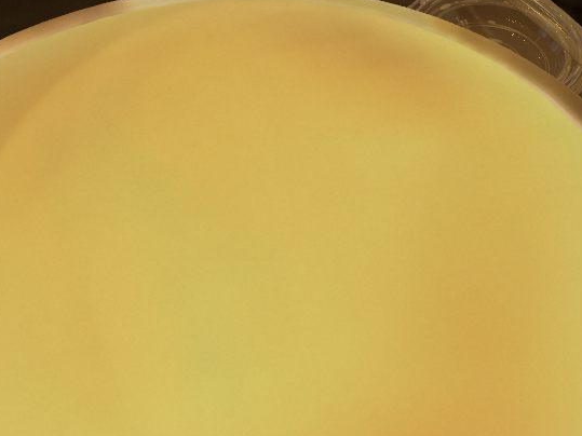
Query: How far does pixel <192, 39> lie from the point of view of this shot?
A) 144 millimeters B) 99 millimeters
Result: B
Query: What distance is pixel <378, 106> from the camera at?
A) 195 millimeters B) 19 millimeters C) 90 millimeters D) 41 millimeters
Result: C
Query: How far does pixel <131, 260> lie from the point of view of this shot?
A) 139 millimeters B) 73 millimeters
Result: B
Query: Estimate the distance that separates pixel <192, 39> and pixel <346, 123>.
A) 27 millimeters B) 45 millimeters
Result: A
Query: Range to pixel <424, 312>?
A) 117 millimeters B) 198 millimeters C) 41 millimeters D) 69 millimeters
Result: D
